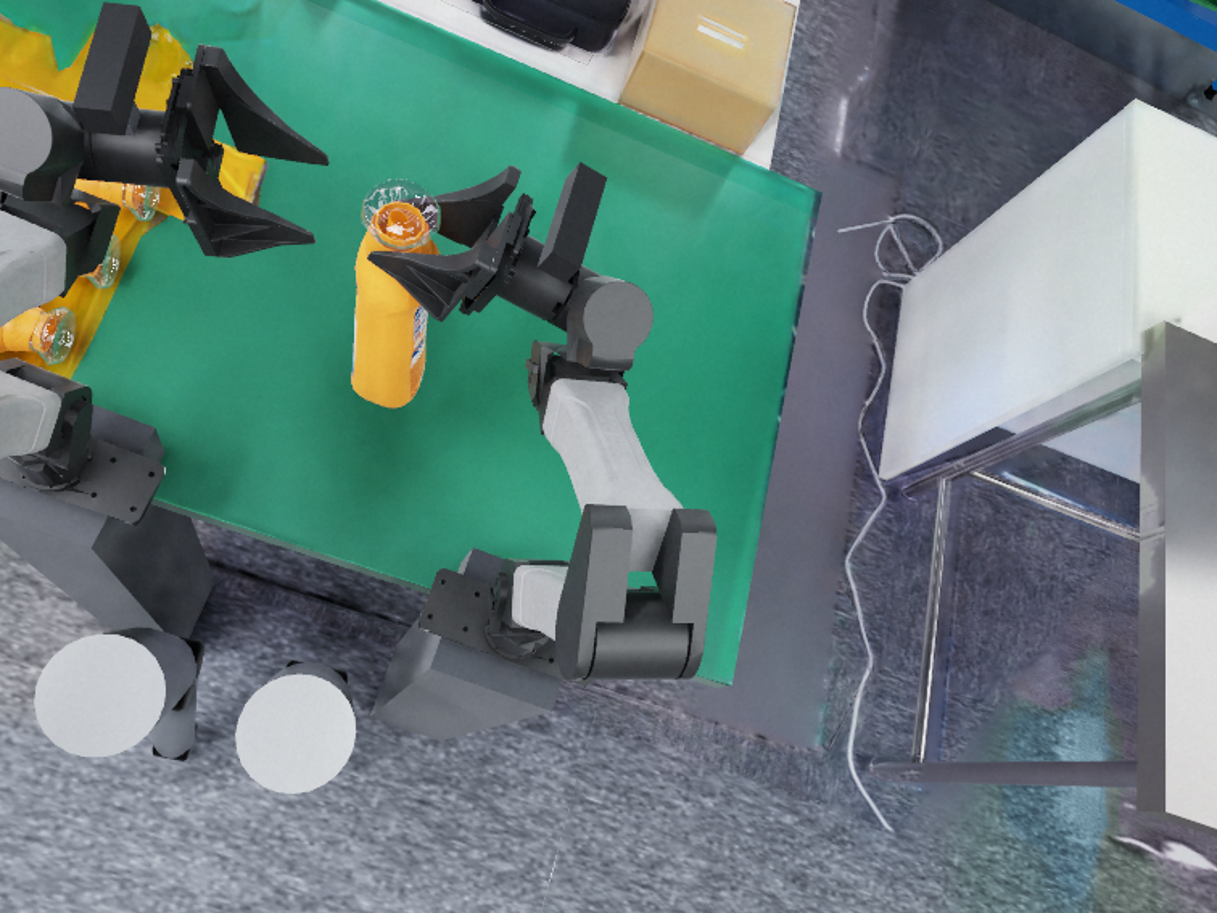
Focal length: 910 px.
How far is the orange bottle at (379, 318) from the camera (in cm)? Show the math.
Physical size ≈ 6.8 cm
Edge pixels: (354, 317), (426, 320)
Size in pixels = √((426 - 354)² + (320 - 317)²) = 72 px
Distance = focal length · physical size / size in pixels = 910 · 6.8 / 72 = 85.9 cm
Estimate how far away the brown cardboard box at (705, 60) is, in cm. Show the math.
Physical size ≈ 23.5 cm
Edge pixels: (634, 40), (782, 83)
Size in pixels = √((782 - 634)² + (83 - 40)²) = 154 px
Distance = focal length · physical size / size in pixels = 910 · 23.5 / 154 = 138.9 cm
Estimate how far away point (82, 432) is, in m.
0.84
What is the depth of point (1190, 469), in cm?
141.5
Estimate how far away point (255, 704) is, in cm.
95.7
